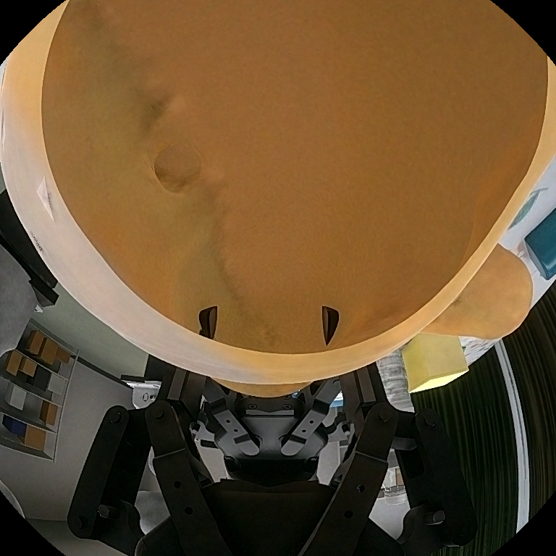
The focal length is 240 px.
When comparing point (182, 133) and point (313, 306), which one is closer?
point (182, 133)

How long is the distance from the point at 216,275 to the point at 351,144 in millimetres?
105

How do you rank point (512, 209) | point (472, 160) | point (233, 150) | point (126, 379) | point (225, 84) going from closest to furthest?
point (512, 209) → point (472, 160) → point (225, 84) → point (233, 150) → point (126, 379)

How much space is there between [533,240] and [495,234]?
26.4 centimetres

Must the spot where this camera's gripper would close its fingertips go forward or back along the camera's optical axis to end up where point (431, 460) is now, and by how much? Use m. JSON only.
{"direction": "back", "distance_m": 0.062}

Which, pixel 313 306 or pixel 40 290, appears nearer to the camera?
pixel 313 306

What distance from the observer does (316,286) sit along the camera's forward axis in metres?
0.153

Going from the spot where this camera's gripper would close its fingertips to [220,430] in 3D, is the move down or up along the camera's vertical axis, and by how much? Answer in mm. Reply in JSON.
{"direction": "down", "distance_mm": 72}

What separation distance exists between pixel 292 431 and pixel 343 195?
142 millimetres

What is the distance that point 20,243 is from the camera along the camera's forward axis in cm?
16.5

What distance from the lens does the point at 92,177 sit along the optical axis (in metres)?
0.062

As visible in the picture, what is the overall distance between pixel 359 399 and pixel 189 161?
128mm

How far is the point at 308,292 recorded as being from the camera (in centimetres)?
15.9

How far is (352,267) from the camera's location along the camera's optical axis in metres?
0.111

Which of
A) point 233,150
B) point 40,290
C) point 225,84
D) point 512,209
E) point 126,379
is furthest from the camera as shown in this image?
point 126,379

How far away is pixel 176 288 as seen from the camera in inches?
4.08

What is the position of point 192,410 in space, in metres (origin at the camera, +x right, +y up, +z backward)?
(-0.037, -0.057, -0.088)

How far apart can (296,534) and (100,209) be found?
0.121 m

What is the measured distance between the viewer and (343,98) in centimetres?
7.5

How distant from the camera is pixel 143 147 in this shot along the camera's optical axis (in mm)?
77

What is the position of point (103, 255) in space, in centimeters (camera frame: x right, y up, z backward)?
(-5.5, 0.7, -6.2)

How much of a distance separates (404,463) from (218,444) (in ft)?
0.417

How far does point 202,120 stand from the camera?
0.288 feet

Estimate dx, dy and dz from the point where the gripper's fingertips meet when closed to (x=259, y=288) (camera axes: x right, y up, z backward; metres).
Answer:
(-0.010, 0.028, -0.053)

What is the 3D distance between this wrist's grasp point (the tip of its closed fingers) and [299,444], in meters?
0.078

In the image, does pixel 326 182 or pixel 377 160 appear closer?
pixel 377 160

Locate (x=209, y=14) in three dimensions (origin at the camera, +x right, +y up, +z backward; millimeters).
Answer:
(-25, 96, -47)
